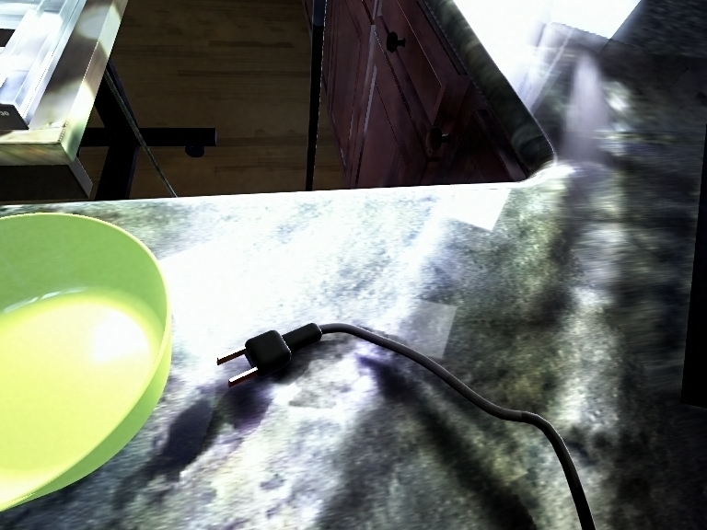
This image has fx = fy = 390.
<question>Given the point at <318, 20> and the point at <297, 345>, return the one closer to the camera. Return JSON.</question>
<answer>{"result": "point at <297, 345>"}</answer>
<question>The point at <281, 346> — depth? [mm] Return JSON.</question>
<answer>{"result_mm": 183}</answer>
<question>In three-dimensional space, how far apart are the point at <303, 345> and the point at <374, 333>? [mm] Return JSON.</question>
<answer>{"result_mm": 38}</answer>
<question>Guess how far the point at <374, 333> is from the lens. [mm] Return JSON.</question>
<answer>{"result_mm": 203}</answer>
